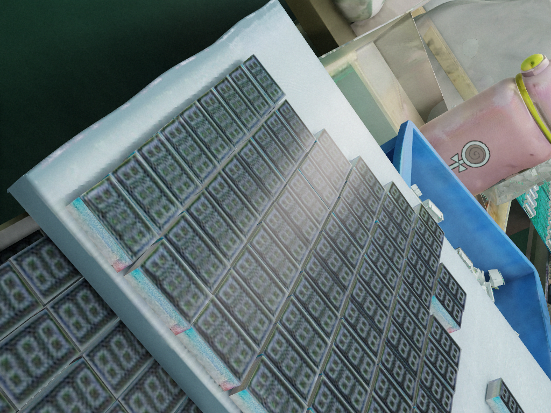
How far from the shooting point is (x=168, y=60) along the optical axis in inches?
69.52

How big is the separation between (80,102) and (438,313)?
4.097 ft

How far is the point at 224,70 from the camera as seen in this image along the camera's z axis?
0.892 feet

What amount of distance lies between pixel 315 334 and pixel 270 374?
0.031m

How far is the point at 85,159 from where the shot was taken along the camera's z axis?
190 millimetres

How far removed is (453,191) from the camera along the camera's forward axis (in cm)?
51.3

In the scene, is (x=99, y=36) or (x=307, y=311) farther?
(x=99, y=36)

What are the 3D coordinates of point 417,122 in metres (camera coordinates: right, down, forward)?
(0.154, -0.091, 0.701)

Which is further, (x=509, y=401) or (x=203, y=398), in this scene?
(x=509, y=401)

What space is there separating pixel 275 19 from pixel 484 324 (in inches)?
8.05

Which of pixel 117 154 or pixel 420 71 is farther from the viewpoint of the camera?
pixel 420 71

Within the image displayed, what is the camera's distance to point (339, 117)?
0.344m

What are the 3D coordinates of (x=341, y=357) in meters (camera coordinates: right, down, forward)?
(0.023, 0.054, 0.230)

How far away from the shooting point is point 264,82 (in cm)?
28.0

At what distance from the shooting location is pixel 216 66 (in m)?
0.268

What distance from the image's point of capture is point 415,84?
70.6cm

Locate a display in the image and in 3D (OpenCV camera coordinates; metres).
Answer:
[234, 128], at (-0.015, -0.030, 0.246)

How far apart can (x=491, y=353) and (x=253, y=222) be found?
0.195 metres
